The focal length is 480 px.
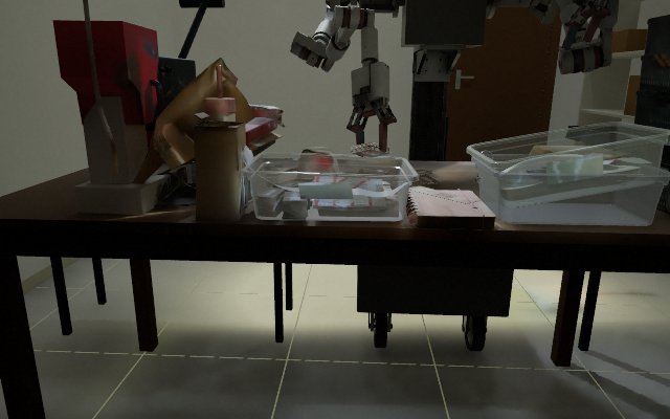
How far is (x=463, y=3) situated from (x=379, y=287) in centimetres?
102.1

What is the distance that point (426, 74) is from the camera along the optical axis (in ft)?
6.178

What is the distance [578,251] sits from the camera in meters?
0.998

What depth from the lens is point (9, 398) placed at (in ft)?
3.776

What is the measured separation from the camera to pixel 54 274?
6.265 feet

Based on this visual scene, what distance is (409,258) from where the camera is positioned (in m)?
1.020

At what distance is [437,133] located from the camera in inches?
79.02

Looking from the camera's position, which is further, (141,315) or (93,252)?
(141,315)

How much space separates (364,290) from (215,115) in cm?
93.7

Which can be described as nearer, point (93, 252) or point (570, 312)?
point (93, 252)

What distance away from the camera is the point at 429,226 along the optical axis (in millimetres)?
958

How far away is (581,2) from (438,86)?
805mm

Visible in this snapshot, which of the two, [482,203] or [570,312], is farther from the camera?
[570,312]

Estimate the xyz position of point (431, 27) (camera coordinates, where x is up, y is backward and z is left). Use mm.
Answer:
(620, -1635, -331)

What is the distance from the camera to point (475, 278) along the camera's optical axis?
1.714 meters

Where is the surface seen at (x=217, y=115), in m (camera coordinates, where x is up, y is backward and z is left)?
(0.205, -1.047, 0.258)

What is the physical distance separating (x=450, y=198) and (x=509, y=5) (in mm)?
962
